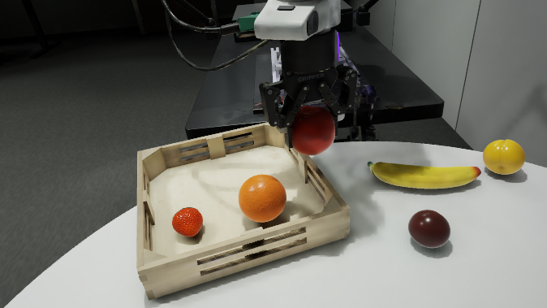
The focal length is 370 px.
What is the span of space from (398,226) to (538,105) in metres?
1.297

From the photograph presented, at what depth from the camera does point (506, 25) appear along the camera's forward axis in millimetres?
1583

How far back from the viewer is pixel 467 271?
0.458m

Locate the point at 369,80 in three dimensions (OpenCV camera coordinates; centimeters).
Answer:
(26.6, -20.4, 100.1)

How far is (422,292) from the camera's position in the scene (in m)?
0.440

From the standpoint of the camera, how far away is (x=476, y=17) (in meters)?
1.800

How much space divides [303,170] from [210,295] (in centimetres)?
25.2

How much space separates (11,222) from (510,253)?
82.35 inches

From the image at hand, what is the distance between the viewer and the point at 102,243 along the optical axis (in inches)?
22.23

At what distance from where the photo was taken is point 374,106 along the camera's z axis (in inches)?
33.73

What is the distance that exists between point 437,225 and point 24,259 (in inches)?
68.58

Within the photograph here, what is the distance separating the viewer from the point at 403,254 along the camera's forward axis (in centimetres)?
49.0

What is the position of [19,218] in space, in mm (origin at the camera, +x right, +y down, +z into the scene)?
(-1243, 314, 1852)

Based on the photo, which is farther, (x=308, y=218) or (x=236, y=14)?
(x=236, y=14)

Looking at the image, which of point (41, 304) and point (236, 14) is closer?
point (41, 304)

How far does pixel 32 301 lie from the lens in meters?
0.487

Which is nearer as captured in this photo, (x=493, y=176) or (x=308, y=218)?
(x=308, y=218)
